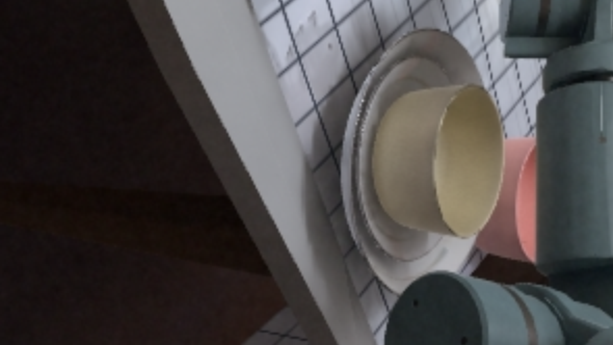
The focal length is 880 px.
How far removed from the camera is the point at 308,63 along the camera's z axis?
611mm

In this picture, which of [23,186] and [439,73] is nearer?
[439,73]

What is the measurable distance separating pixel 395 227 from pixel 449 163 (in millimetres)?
73

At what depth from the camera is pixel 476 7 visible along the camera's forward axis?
0.786 metres

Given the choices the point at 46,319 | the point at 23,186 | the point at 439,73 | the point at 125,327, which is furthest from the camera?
the point at 125,327

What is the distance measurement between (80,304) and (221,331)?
0.338 m

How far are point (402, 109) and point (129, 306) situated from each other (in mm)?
906

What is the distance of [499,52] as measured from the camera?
825 millimetres

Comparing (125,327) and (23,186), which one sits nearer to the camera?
(23,186)

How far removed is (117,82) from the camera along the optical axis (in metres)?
1.388

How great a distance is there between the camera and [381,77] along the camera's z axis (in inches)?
24.95

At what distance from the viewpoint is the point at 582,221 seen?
0.516m

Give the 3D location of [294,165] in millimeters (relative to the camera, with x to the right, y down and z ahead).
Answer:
(-9, -5, 607)

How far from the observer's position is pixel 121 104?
54.99 inches

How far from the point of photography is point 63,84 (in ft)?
4.281

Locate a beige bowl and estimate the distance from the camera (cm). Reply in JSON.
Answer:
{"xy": [431, 173], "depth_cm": 60.6}

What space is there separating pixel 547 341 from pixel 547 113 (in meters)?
0.161

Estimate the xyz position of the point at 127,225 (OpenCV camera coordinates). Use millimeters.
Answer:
(-169, 50, 822)
